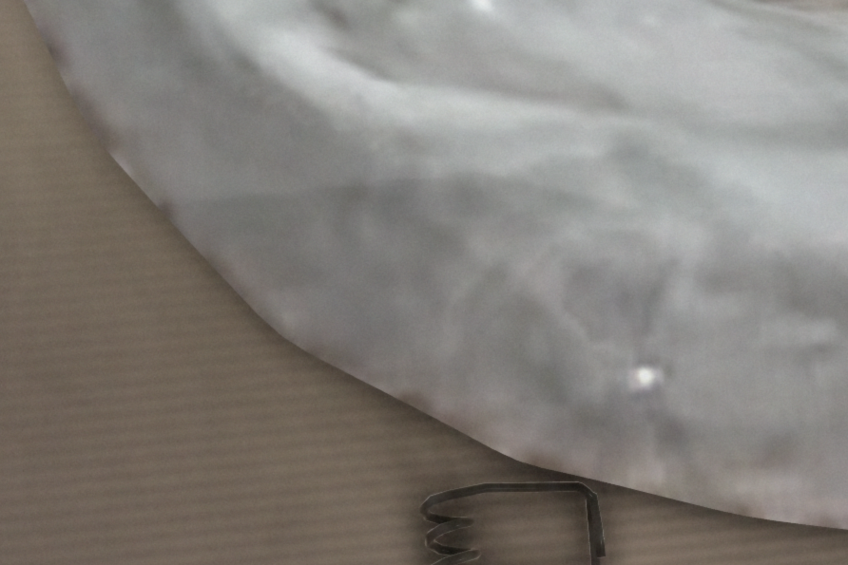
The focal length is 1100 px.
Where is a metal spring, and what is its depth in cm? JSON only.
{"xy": [598, 547], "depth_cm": 12.8}
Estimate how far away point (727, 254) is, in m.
0.116
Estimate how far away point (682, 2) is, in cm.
13.7
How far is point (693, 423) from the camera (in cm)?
11.8
